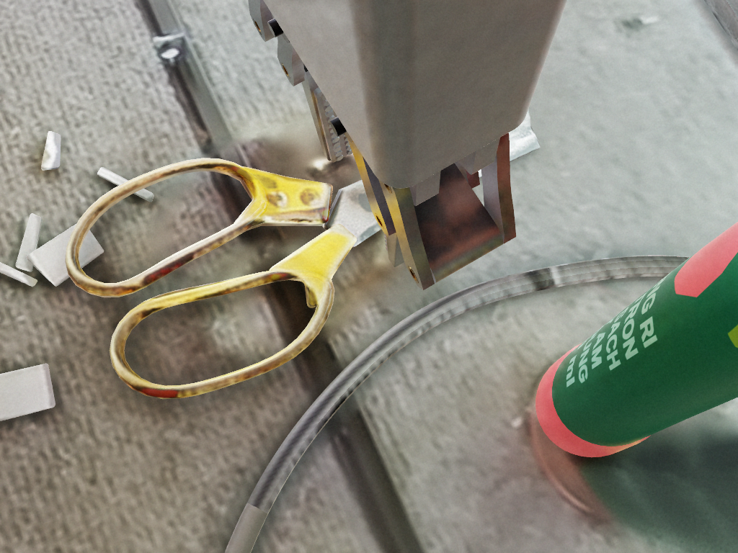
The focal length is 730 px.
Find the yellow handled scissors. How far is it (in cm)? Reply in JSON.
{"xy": [285, 200], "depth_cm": 28.9}
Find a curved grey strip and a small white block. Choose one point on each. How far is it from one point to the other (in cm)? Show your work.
Curved grey strip: at (255, 521), depth ≈ 24.6 cm
Small white block: at (37, 393), depth ≈ 25.9 cm
Offset in the image plane ≈ 8.9 cm
Depth offset = 25.9 − 24.6 = 1.3 cm
Total distance = √(offset in the image plane² + depth offset²) = √(8.9² + 1.3²) = 9.0 cm
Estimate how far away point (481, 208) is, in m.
0.22
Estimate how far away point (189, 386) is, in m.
0.26
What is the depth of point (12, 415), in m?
0.26
